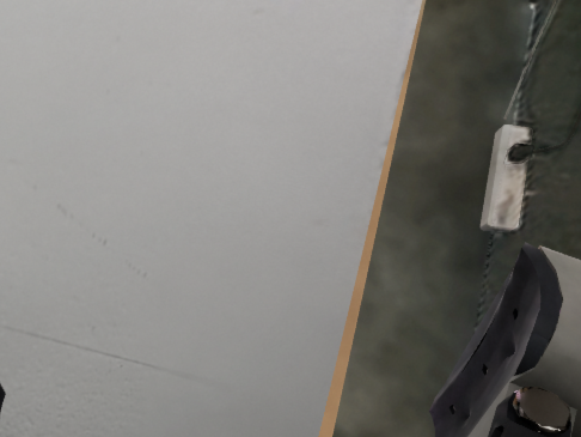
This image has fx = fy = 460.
1. Any idea how far the white power strip at [506, 163] is from the point at [252, 104]?
Somewhere around 775 mm.
2. Can you tell how far the point at [563, 268] is from the camera?
It's 88 mm away.
3. The white power strip at [506, 163] closer than 400 mm to the lens? Answer yes or no.
no
4. The point at [252, 104] — depth?
Estimated at 334 mm.
